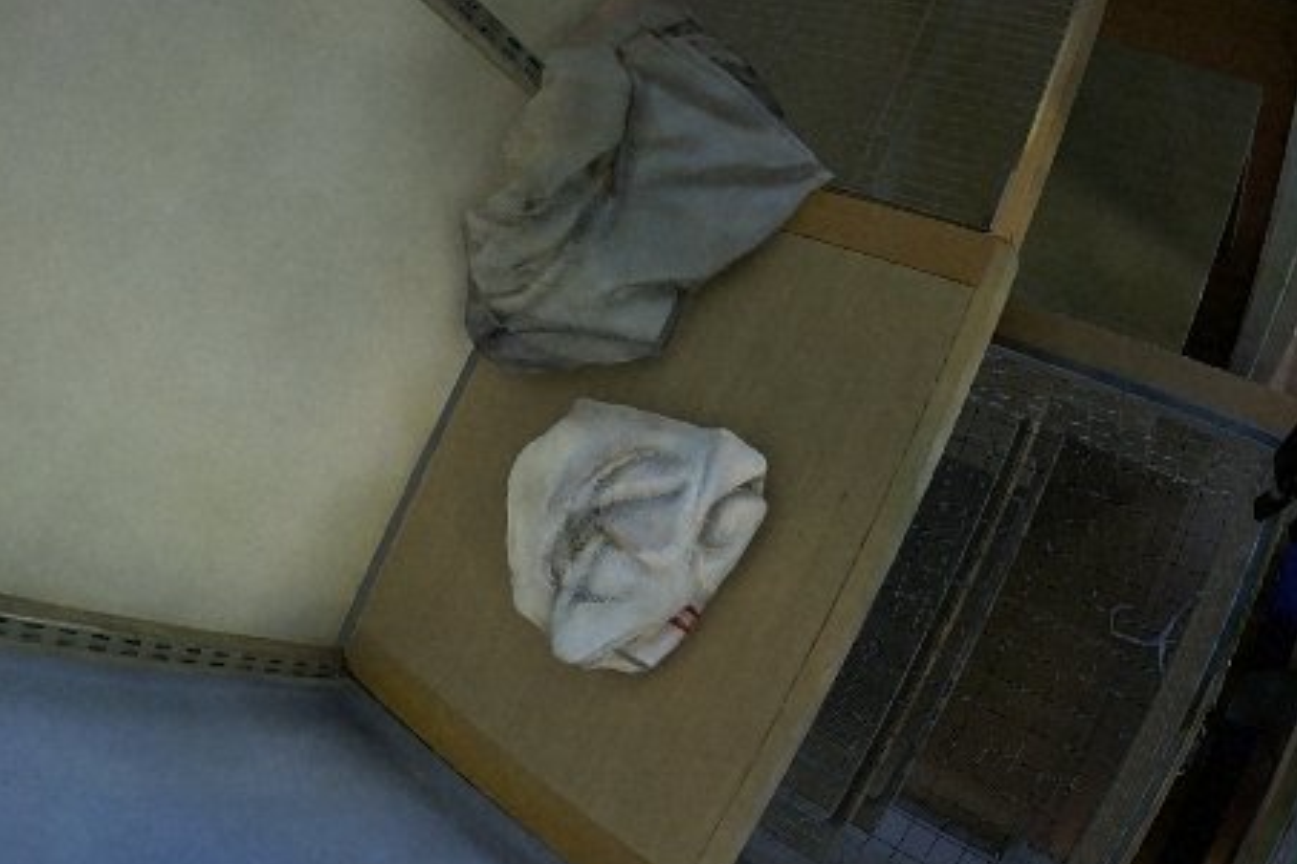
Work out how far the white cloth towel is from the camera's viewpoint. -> 0.665 m.
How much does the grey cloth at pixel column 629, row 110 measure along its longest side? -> 0.365 m.
